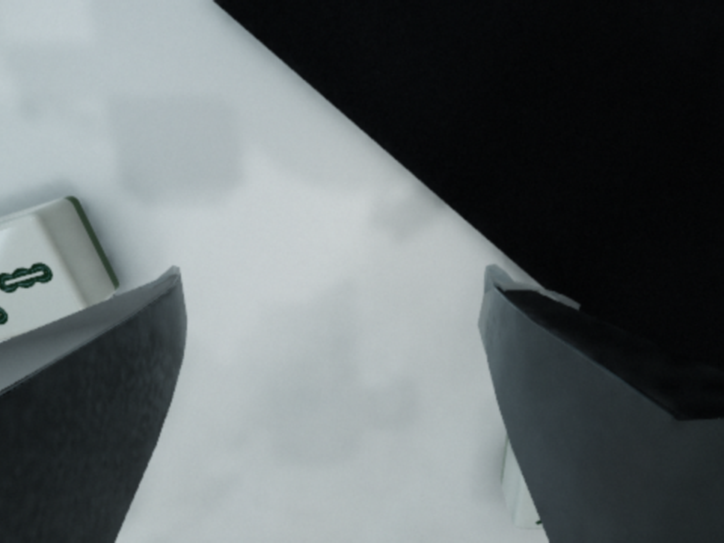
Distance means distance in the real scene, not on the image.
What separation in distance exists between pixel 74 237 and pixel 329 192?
2.98 inches

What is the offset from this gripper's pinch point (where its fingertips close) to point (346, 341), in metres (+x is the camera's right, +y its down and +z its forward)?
(0.000, 0.016, 0.071)

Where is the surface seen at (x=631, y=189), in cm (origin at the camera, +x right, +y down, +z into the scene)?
(7.5, -2.3, 14.9)

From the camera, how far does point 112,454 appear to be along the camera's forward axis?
0.073m

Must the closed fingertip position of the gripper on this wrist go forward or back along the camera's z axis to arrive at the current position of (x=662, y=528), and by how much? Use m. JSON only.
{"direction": "back", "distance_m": 0.052}

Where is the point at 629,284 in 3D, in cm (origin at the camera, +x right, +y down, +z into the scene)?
(8.0, 0.4, 16.0)

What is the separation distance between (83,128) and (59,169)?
1.6 cm

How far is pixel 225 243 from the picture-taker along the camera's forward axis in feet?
0.539

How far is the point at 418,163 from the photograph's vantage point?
14.9 centimetres

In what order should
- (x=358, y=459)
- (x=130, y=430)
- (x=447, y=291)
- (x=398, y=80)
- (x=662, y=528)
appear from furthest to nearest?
(x=358, y=459), (x=447, y=291), (x=398, y=80), (x=130, y=430), (x=662, y=528)

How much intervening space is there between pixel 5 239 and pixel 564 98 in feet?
0.509

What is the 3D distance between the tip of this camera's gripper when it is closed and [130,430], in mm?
43

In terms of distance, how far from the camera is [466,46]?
13.7 cm

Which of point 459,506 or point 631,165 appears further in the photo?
point 459,506

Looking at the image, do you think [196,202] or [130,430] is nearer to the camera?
[130,430]

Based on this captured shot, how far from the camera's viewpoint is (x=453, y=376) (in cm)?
17.9

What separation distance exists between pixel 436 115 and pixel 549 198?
0.040 metres

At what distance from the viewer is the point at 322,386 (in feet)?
0.600

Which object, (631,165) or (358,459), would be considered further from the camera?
(358,459)

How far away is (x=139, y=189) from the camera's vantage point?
15.9 cm

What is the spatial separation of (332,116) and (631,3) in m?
0.079

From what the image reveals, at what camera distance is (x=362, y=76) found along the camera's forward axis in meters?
0.140

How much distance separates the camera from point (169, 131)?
0.152 meters

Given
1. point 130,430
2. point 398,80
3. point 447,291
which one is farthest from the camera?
point 447,291

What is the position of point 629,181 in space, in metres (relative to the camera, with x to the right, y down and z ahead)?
(0.074, -0.025, 0.149)

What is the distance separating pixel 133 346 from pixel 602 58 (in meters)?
0.130

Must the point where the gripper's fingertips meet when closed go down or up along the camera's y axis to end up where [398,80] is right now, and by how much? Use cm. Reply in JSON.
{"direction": "up", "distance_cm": 5.7}
